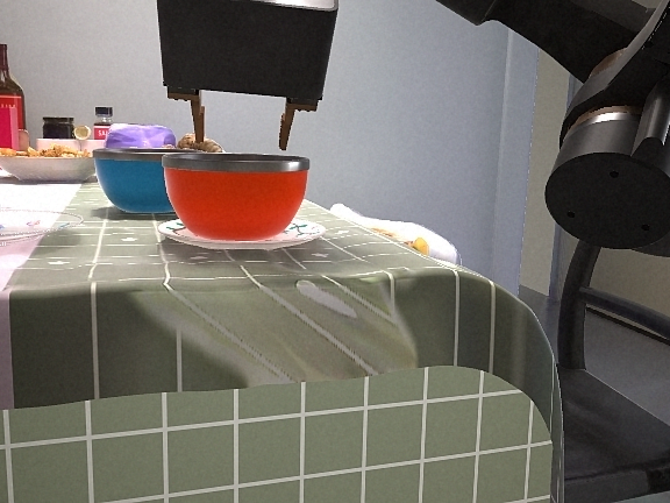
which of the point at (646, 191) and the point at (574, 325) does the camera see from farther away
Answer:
the point at (574, 325)
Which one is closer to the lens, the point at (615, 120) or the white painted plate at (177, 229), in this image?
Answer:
the point at (615, 120)
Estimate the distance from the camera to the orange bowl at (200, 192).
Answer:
about 20.0 inches
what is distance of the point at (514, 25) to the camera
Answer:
about 16.1 inches
